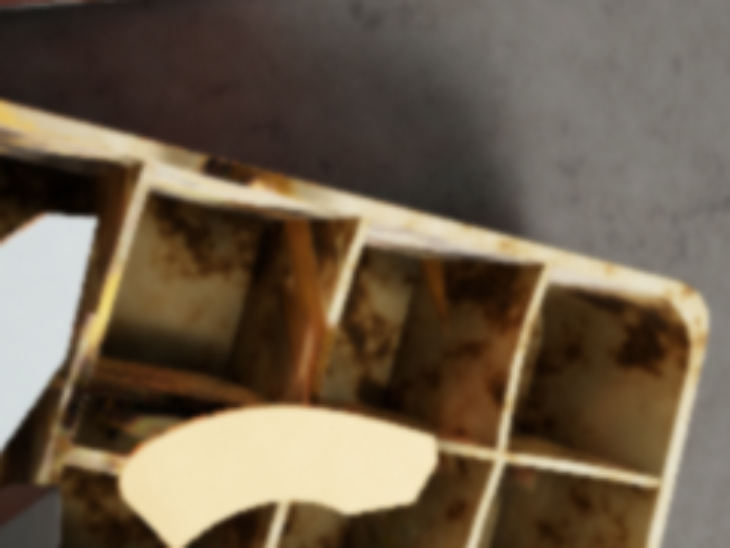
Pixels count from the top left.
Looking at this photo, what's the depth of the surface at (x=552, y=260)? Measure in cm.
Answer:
38.3 cm
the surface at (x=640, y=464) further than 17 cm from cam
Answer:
yes
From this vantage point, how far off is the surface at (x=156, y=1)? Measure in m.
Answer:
0.452 m
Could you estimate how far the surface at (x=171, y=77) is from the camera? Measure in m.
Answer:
0.455 m
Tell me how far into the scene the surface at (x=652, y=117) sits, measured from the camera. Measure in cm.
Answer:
54.0 cm
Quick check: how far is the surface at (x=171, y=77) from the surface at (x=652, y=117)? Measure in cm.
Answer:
23.4 cm
